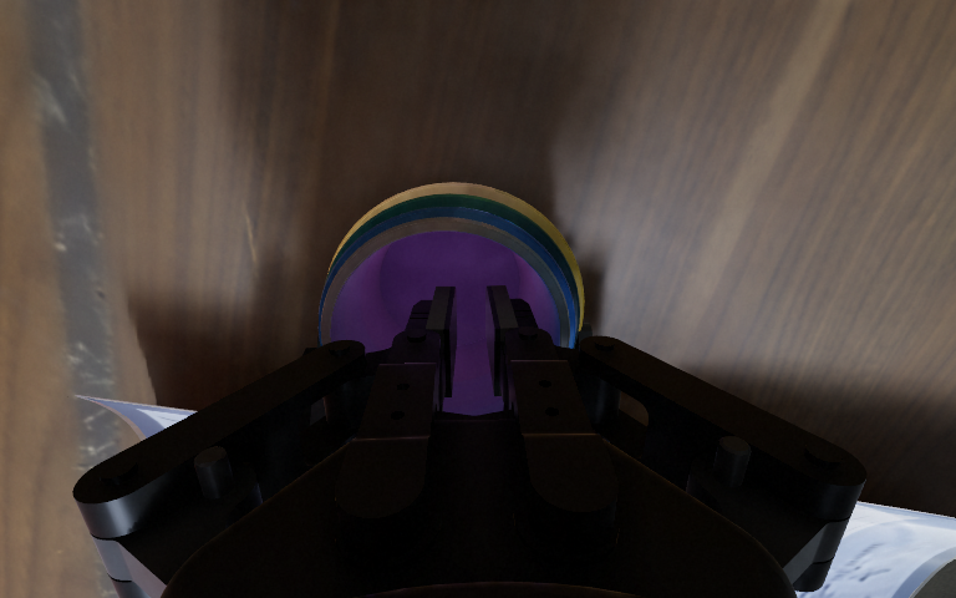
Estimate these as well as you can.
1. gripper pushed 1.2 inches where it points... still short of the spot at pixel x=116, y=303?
yes
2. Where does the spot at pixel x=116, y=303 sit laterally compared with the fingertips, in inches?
6.0 inches left
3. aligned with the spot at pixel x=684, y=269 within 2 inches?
no
